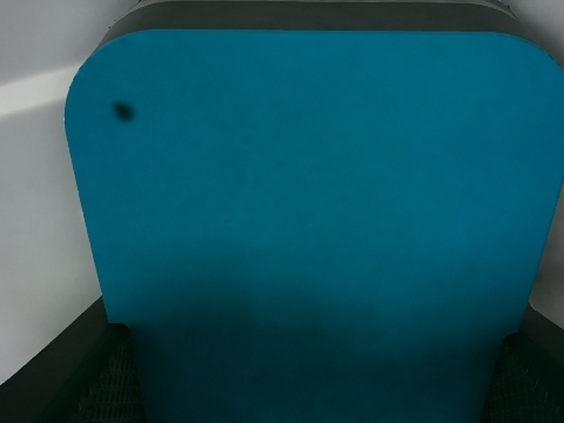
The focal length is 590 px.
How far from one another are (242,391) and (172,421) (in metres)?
0.011

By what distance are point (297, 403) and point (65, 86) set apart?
50mm

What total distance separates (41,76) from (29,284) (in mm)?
34

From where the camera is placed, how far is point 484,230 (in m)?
0.061

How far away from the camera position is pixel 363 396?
2.94 inches

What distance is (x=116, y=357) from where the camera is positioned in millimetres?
66

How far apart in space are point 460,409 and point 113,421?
0.140 feet

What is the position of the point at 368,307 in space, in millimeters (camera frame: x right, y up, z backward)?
(10, -11, -67)

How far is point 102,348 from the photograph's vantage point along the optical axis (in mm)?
64

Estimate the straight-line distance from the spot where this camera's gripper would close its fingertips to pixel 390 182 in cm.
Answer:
3.8

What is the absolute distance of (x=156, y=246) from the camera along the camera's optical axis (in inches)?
2.49

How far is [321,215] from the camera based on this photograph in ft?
0.200

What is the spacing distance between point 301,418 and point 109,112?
1.82 inches

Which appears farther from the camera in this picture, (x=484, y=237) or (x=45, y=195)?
(x=45, y=195)

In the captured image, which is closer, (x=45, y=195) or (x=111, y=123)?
(x=111, y=123)

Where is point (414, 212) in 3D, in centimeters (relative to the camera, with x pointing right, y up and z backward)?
(1.4, 0.0, -6.0)

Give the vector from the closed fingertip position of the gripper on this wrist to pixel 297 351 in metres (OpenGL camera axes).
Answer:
(-0.002, 0.004, 0.016)

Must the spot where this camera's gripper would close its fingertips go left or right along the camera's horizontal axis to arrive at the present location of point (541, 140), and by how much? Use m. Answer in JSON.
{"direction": "right", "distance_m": 0.021}

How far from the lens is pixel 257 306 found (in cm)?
6.7

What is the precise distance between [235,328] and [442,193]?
28mm

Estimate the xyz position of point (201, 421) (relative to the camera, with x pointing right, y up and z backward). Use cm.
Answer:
(-1.1, -2.8, -7.8)

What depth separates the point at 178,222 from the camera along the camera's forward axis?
0.203 feet

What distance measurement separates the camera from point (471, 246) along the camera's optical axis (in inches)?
2.45
